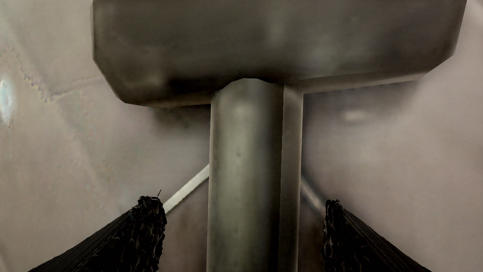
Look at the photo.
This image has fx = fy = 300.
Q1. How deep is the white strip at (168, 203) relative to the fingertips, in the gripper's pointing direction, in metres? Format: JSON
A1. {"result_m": 0.018}

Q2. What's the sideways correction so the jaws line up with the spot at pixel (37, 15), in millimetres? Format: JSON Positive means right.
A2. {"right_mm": -104}

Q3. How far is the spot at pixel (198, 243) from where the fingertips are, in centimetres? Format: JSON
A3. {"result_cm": 3.2}

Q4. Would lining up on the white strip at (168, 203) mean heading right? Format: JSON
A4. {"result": false}

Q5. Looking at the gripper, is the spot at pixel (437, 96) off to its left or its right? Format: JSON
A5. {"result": "right"}

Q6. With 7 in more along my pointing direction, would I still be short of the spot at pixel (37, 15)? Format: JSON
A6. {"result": false}

